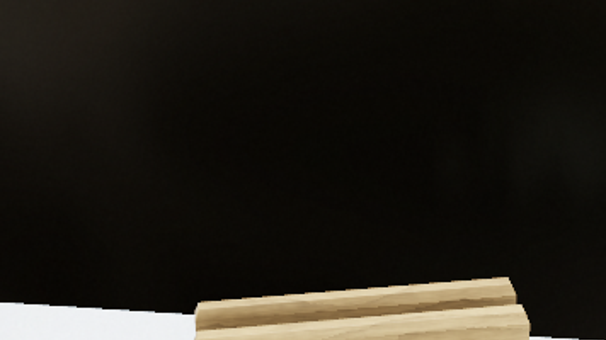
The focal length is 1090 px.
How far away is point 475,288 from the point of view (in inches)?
11.23

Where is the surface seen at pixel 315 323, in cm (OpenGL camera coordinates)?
(0.3, -3.8, -27.3)

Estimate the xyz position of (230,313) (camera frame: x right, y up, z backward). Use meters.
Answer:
(-0.019, -0.037, -0.283)

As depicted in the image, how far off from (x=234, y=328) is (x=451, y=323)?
2.13 inches

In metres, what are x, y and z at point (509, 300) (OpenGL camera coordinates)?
(0.054, -0.034, -0.286)

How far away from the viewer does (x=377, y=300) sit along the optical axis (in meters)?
0.28

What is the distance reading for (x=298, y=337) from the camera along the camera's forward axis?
27.1 centimetres

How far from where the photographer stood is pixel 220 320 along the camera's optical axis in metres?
0.28

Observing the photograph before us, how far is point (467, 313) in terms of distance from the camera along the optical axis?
0.896 feet

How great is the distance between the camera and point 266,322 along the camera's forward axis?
284 mm

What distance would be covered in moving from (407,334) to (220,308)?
1.92 inches

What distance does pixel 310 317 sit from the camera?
0.28 metres

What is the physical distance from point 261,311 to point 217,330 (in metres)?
0.01

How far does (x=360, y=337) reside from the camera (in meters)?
0.27

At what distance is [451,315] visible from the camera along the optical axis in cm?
27.3

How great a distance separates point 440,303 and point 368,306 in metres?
0.02
